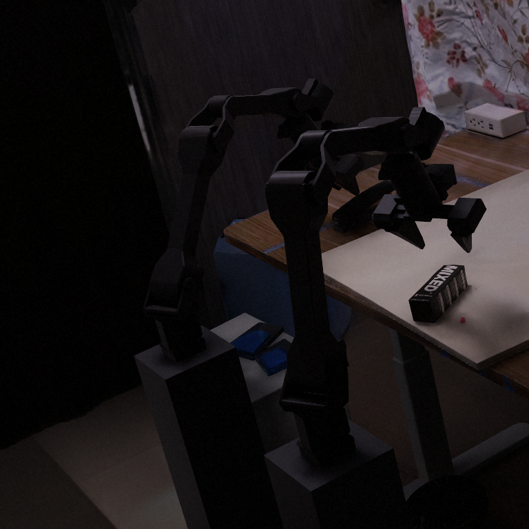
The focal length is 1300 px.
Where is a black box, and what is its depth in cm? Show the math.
Position in the image: (451, 277)
Edges: (427, 281), (450, 305)
Apparent size = sqrt((450 - 427)^2 + (305 - 281)^2) = 33 px
Physical size: about 5.7 cm
Depth = focal length * physical size / apparent size = 1300 * 5.7 / 33 = 224.5 cm
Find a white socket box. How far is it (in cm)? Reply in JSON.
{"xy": [511, 122], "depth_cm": 293.0}
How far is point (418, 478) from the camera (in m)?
3.339
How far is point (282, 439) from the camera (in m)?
3.360
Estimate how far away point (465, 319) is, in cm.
212.3
